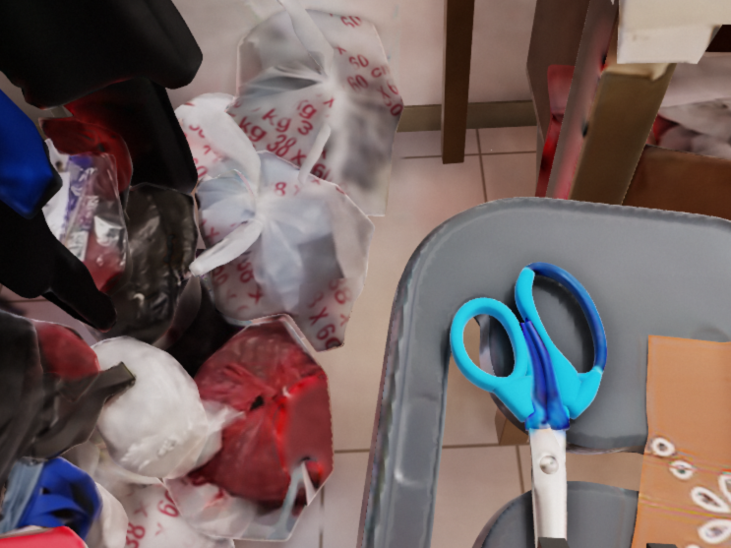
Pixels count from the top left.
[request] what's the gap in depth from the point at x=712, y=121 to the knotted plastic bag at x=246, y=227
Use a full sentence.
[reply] The extra depth of the knotted plastic bag at x=246, y=227 over the point at x=712, y=121 is 50.9 cm.
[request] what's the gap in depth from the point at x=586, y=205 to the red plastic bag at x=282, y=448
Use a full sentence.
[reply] The extra depth of the red plastic bag at x=282, y=448 over the point at x=586, y=205 is 71.1 cm.
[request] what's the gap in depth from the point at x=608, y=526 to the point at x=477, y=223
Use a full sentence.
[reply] The extra depth of the point at x=477, y=223 over the point at x=608, y=526 is 8.8 cm.
